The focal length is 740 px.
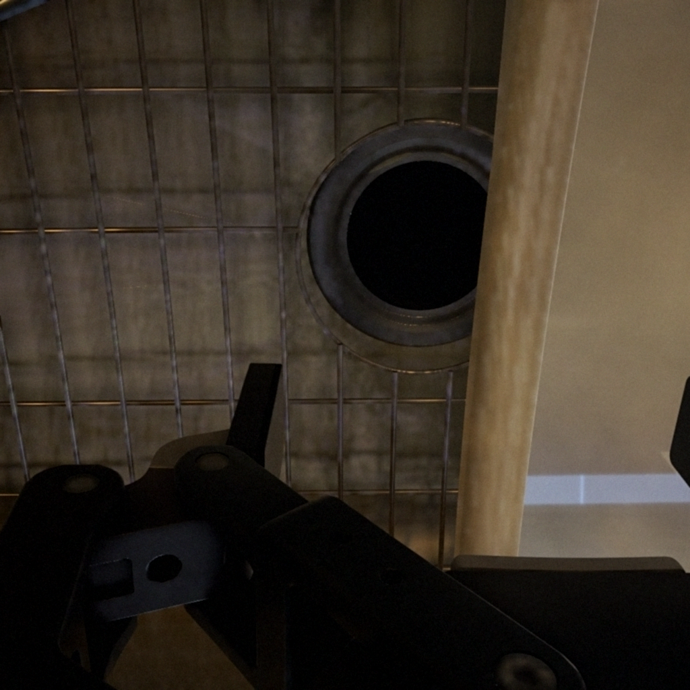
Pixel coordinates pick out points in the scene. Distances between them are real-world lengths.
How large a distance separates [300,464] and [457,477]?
0.288 ft

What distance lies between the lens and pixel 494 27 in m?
0.326

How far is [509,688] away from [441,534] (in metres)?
0.329

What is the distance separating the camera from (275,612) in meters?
0.094

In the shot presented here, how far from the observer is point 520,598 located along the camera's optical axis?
91mm

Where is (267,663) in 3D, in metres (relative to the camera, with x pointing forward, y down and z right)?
(0.099, 0.043, -0.010)

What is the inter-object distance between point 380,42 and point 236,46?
6.4 centimetres

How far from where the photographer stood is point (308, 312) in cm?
38.2

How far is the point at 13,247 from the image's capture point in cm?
36.1

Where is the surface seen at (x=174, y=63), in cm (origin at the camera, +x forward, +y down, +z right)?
(33.0, -12.6, -7.7)

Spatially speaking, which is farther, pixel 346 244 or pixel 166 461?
pixel 346 244

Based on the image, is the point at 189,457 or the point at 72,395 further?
the point at 72,395

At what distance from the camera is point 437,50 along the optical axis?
33.1 centimetres

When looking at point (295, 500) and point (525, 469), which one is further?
point (525, 469)

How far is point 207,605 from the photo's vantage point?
11.5 cm

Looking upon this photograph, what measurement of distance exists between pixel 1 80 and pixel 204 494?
297 mm

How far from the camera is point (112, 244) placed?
0.364 metres

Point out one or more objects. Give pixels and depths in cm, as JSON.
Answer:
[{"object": "metal sink grid", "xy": [113, 90], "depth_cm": 30.8}]
